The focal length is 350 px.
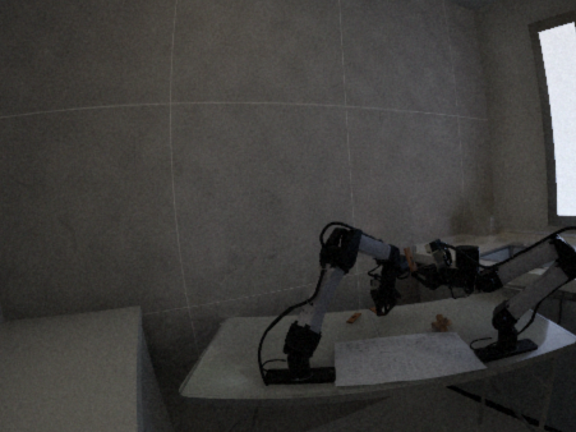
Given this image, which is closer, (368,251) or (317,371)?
(317,371)

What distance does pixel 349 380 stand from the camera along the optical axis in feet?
2.919

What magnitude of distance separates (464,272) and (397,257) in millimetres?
278

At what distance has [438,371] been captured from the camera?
85.5 cm

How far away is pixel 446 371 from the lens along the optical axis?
84.6cm

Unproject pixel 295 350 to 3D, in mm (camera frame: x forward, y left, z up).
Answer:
(943, -11, -375)

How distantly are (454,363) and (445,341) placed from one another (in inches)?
5.95

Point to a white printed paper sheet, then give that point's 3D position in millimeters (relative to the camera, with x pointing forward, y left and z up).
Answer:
(414,353), at (987, -376, -432)

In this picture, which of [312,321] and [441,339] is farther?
[441,339]

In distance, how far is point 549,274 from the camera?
0.758 m

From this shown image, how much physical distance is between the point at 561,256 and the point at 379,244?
56.6 centimetres

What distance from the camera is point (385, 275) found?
1.149 metres

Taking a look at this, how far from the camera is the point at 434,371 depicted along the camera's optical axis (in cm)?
86.0

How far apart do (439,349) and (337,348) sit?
330 millimetres

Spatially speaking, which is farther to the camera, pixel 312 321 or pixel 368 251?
pixel 368 251

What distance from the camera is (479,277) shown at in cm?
85.7

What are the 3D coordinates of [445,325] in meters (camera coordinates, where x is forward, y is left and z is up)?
(1.100, -0.532, -0.388)

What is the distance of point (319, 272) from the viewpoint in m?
0.998
